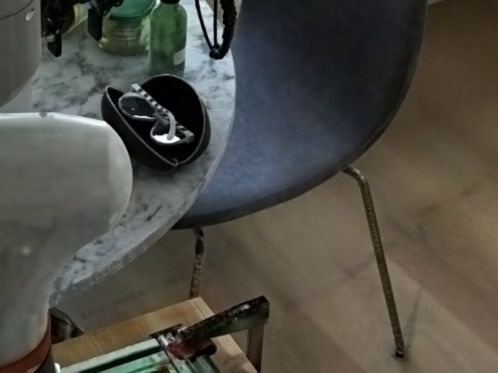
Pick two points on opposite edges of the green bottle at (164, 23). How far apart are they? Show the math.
True span ≈ 4.9 cm
Edges: (149, 23), (187, 25)
Span in the image = √((187 - 149)² + (25 - 23)²) = 38 px
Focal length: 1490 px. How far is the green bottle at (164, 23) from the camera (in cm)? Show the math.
Depth = focal length × true span / span in the image = 1490 × 4.9 / 38 = 192.1 cm
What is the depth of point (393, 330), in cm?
254.5
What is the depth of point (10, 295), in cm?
123.8
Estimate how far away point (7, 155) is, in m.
1.20
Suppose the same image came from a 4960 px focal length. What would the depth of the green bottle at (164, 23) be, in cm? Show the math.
Depth = focal length × true span / span in the image = 4960 × 4.9 / 38 = 639.6 cm
